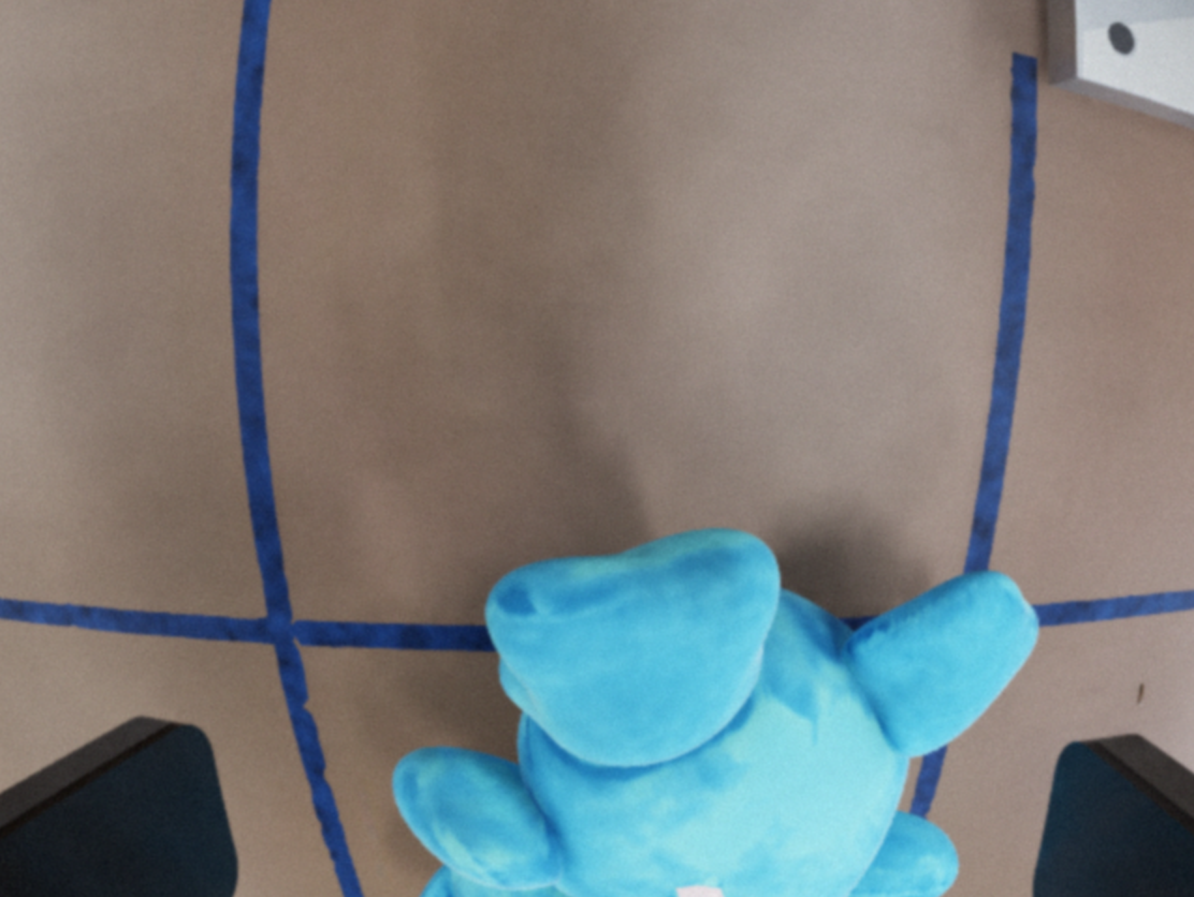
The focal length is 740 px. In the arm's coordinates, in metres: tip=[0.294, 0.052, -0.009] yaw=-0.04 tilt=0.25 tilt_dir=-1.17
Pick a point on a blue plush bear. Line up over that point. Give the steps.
Blue plush bear: at (652, 800)
Spot straight below the gripper: (610, 586)
Error right in the image ~ 0.006 m
Error up in the image ~ -0.056 m
Image right, in the arm's axes = (cos(yaw), sin(yaw)) = (cos(-0.04), sin(-0.04)) = (0.999, -0.040)
Image up, in the arm's axes = (-sin(yaw), cos(yaw)) = (0.040, 0.999)
Move = error right * image right + error up * image up = 0.006 * (0.999, -0.040) + (-0.056) * (0.040, 0.999) = (0.004, -0.056) m
Target = tip + move = (0.294, 0.052) + (0.004, -0.056) = (0.298, -0.004) m
Length of the move = sqrt(0.004**2 + (-0.056)**2) = 0.056 m
Lined up before the move (within 0.02 m)? 0.056 >= 0.02, so no
